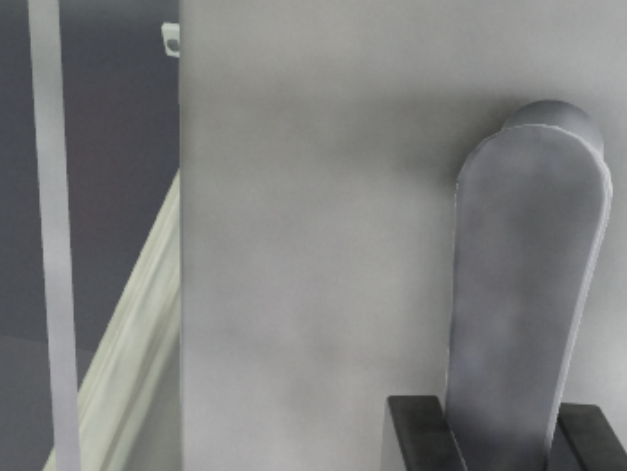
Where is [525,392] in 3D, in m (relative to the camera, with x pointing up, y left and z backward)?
(-0.020, -0.026, -0.156)

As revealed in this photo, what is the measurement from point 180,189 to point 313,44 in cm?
3.2

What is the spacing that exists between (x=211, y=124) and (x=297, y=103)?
14 millimetres

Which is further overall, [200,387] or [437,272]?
[200,387]

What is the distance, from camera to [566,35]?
0.165 metres

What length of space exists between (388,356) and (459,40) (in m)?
0.051

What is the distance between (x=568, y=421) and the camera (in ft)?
0.533

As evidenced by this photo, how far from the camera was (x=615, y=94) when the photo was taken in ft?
0.547

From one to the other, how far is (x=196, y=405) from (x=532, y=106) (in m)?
0.077

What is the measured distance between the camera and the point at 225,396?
0.204m

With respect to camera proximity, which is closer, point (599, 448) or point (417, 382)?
point (599, 448)

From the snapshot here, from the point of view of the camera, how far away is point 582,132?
0.163 m

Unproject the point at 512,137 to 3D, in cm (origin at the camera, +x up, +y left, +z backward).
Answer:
(1.2, -2.4, -15.1)

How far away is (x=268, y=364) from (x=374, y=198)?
0.114 ft

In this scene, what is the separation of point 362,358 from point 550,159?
0.185 feet

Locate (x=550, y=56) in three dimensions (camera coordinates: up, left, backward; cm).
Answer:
(2.4, -3.1, -16.7)

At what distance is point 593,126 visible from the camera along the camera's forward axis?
0.550ft

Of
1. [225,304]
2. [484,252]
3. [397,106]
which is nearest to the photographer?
[484,252]

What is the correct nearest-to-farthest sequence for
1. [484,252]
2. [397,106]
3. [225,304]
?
[484,252] < [397,106] < [225,304]

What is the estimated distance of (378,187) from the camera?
18.2 centimetres

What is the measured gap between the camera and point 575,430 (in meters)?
0.160

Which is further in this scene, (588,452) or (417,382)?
(417,382)

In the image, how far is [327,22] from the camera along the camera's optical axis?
0.174 meters
